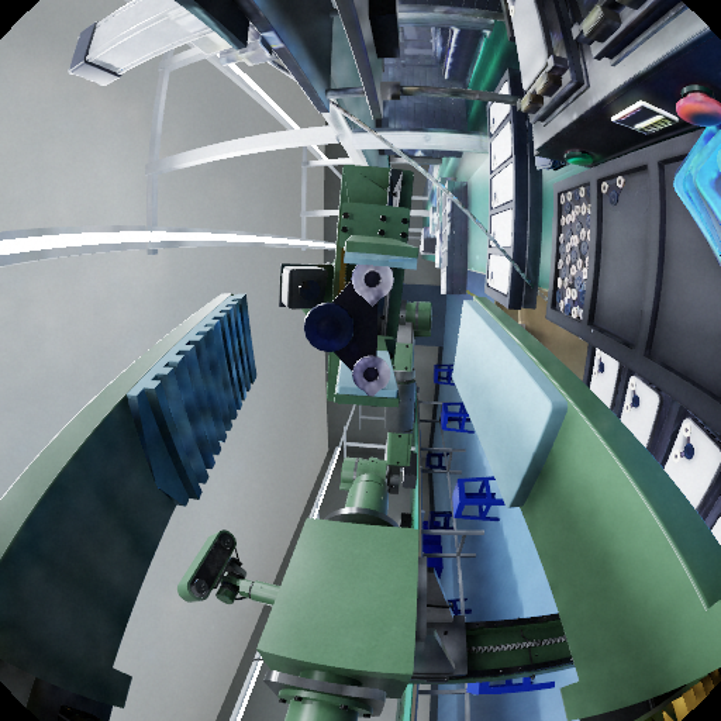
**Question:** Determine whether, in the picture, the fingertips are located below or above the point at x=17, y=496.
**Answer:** Above.

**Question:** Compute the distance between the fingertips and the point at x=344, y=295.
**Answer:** 32 mm.

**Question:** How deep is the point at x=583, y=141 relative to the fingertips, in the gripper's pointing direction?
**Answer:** 229 mm.

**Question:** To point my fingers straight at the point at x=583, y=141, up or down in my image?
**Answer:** Up.

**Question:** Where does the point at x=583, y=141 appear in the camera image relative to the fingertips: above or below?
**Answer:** Above.

